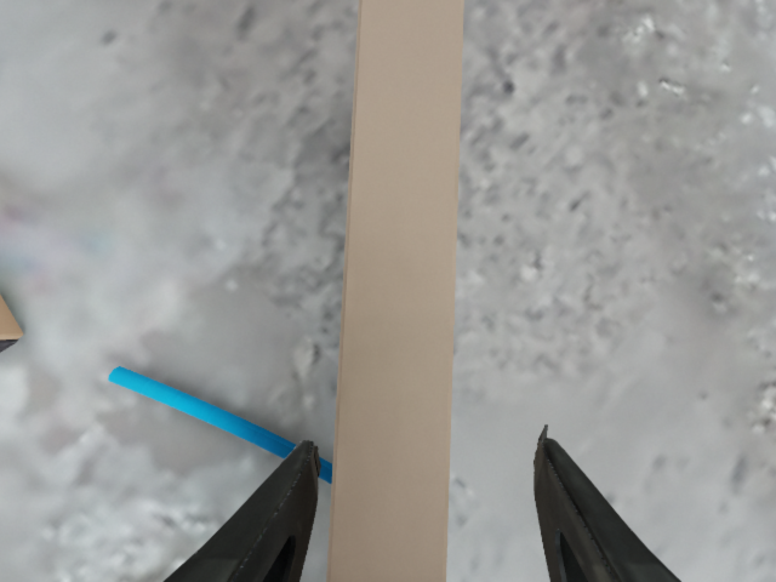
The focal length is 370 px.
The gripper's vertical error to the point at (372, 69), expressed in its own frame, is 0.09m up.
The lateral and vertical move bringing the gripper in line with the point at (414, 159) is 0.00m left and 0.07m up.
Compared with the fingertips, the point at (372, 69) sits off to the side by 0.01m left.
